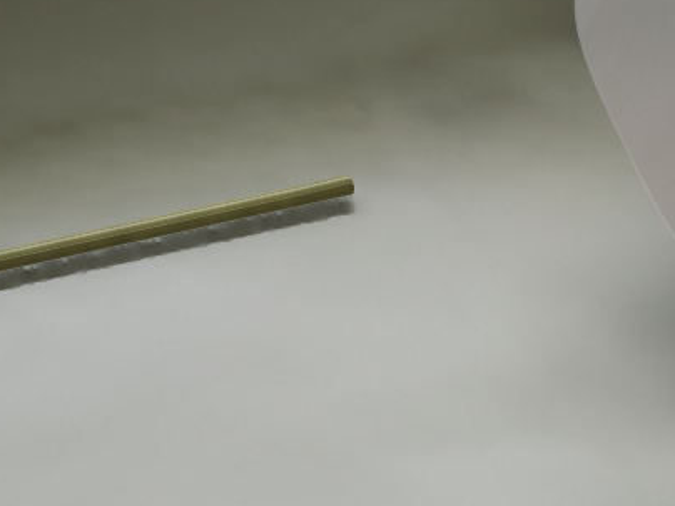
**Not the pixel distance, the real one: how far is the surface at x=319, y=216 from the thin yellow rod at x=303, y=194?**
0.4 centimetres

**Distance of the thin yellow rod at x=303, y=194 from the lens?**
52.1 centimetres

**Camera distance of the surface at x=40, y=445?**
47.5 centimetres

